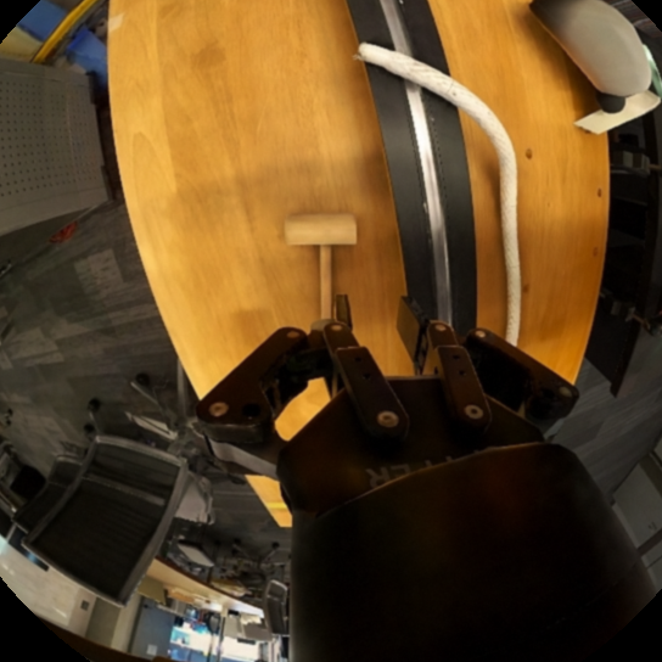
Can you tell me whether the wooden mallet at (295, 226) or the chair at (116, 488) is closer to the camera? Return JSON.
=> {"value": "wooden mallet"}
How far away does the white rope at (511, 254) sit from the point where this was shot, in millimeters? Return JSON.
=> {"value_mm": 268}
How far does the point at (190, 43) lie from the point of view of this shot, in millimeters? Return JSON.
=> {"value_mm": 170}
